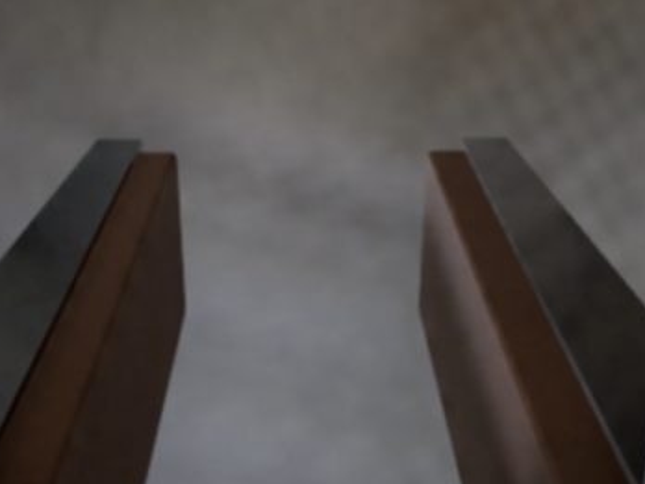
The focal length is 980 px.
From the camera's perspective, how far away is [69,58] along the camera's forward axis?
163 mm

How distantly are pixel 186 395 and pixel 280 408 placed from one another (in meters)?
0.02

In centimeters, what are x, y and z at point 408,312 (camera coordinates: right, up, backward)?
(1.6, -1.3, -18.3)

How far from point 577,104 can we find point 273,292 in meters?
0.08

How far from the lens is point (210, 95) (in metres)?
0.17

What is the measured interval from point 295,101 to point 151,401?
4.73 inches

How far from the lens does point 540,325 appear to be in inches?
2.07

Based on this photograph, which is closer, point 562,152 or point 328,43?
point 328,43

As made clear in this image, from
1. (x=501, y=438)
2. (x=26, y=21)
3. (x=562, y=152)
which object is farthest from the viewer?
(x=562, y=152)

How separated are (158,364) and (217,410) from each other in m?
0.10

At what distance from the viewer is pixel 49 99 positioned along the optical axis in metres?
0.16

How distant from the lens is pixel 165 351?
2.89 inches

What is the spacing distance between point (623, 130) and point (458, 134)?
4.3cm

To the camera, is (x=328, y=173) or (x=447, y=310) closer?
(x=447, y=310)

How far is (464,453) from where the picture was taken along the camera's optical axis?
0.06 m

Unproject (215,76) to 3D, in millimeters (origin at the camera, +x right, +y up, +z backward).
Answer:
(-19, 29, -174)

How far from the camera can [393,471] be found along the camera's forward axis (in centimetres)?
17.7

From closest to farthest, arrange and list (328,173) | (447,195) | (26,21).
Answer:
(447,195) < (26,21) < (328,173)

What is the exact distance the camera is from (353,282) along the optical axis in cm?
17.9

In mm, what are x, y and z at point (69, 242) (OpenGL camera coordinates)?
(-16, 0, -61)

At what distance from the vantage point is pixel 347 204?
7.14 inches

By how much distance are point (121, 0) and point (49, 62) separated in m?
0.02

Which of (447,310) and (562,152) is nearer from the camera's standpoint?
(447,310)
